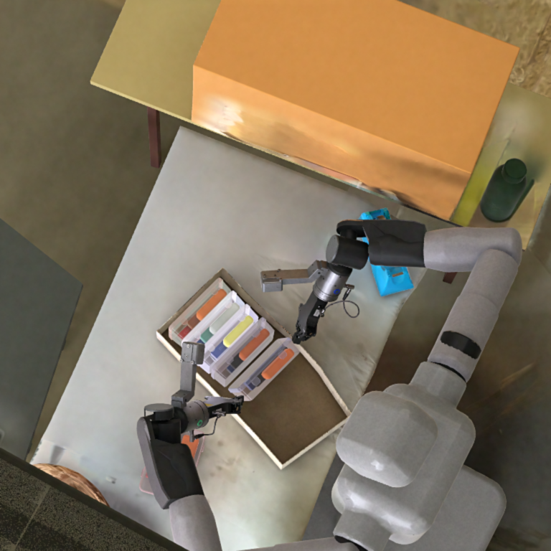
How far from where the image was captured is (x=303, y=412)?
4.38 meters

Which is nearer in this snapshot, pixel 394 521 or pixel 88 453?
pixel 394 521

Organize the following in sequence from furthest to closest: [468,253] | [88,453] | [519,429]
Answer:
[519,429] → [88,453] → [468,253]

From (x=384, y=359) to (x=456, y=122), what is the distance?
1.10m

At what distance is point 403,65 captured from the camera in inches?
164.64

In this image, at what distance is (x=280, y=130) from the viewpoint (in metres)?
4.34

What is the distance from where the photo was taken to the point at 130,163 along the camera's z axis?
521.8cm

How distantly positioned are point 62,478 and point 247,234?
681 mm

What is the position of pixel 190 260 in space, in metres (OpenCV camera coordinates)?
(-0.189, -0.033, 4.457)

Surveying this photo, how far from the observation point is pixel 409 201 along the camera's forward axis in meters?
4.46

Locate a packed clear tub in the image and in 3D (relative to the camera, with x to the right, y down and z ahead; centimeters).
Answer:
(269, 366), at (-1.3, 19.4, 425.5)

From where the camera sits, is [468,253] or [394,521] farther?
[468,253]

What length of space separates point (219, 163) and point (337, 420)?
2.098ft

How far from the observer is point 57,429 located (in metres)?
4.35

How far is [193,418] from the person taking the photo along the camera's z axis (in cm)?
407.9

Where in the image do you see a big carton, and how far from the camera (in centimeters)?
(366, 76), 417.3 centimeters

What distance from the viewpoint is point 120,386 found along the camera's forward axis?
4.38 m

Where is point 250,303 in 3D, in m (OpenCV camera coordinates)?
(-0.056, 0.061, 4.418)

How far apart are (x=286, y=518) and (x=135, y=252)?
2.224ft

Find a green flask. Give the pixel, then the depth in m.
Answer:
[492,205], 4.397 m
